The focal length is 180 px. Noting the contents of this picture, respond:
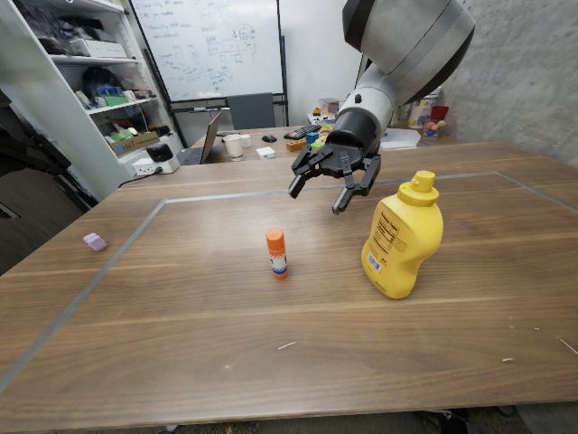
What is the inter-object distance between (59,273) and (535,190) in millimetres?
1136

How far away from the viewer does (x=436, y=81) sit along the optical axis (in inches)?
10.45

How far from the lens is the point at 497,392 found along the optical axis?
0.670 ft

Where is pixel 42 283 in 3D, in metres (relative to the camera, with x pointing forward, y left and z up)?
(0.358, 0.479, -0.129)

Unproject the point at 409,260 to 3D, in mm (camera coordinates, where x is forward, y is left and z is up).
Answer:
(234, -154, -56)

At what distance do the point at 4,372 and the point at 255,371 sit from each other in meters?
0.343

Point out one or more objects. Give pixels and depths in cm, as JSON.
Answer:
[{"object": "glue stick", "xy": [280, 271], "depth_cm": 31.2}, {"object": "mustard bottle", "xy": [405, 251], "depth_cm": 23.2}, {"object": "laptop", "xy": [200, 152], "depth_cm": 100.4}, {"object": "white power strip box", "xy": [173, 165], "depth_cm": 72.4}]

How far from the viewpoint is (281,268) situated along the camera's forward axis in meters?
0.308

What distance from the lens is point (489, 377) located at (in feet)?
0.703

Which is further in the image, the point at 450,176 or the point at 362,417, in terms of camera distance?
the point at 362,417

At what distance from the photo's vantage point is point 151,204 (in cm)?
55.4

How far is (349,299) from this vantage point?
0.295m

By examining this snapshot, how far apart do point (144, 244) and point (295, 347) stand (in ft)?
1.308

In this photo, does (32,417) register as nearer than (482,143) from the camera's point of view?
Yes

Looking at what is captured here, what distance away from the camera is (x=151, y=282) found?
1.127 feet

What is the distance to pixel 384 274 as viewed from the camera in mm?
278

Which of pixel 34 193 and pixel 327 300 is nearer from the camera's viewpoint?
pixel 327 300

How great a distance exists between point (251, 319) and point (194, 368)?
3.44 inches
